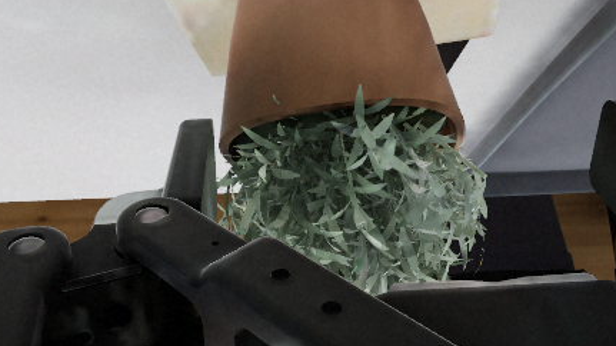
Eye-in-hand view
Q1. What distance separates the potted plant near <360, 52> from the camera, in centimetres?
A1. 22.0 centimetres from the camera.

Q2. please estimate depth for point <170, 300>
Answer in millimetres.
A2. Approximately 115 millimetres.

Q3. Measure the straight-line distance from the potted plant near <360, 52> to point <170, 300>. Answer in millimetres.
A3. About 126 millimetres.

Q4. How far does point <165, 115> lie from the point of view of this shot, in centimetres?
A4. Depth: 54.2 centimetres.

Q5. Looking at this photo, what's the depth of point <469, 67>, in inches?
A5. Its depth is about 19.0 inches.

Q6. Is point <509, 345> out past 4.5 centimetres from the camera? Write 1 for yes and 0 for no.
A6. 1

